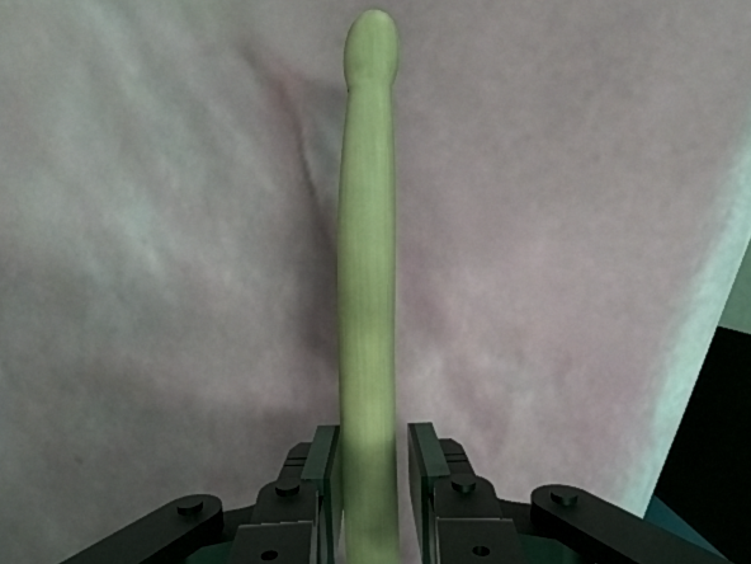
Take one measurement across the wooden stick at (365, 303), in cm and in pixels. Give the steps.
Real size ≈ 1.5 cm
Opposite edges: (337, 303), (395, 303)
Size in pixels = 395 − 337 = 58 px
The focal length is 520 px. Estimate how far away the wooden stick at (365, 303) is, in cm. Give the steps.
Depth = focal length × real size / size in pixels = 520 × 1.5 / 58 = 13.4 cm
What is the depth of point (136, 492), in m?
0.19
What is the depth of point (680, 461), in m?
0.40
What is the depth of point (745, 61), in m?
0.17
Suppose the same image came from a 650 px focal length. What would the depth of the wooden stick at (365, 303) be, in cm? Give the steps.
Depth = focal length × real size / size in pixels = 650 × 1.5 / 58 = 16.8 cm
